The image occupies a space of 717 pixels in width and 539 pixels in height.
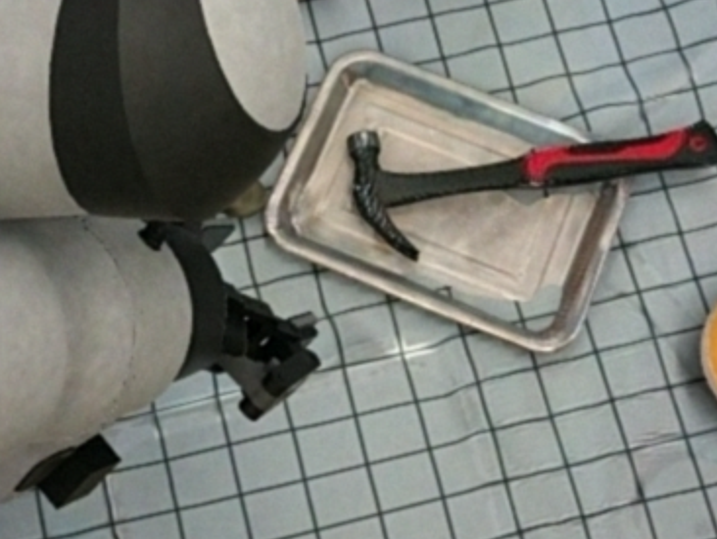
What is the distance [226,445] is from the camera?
2.569 ft

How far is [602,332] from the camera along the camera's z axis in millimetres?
817

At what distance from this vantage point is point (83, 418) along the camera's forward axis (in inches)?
15.24

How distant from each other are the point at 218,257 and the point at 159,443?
146 millimetres

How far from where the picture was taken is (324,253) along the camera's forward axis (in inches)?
31.78

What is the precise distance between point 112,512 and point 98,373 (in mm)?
421

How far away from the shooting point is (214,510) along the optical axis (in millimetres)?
770

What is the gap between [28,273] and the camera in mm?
341

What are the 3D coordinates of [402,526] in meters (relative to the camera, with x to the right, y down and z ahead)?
(0.031, 0.183, 0.773)

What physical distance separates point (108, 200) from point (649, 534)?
58.2 centimetres

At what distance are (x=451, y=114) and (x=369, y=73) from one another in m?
0.073

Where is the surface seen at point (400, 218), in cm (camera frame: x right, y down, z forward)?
(3.2, -3.9, 83.4)

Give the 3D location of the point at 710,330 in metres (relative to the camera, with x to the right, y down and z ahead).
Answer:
(0.246, 0.043, 0.767)

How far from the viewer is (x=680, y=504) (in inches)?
30.81

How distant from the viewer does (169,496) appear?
30.36 inches

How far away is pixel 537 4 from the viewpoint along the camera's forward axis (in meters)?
0.892
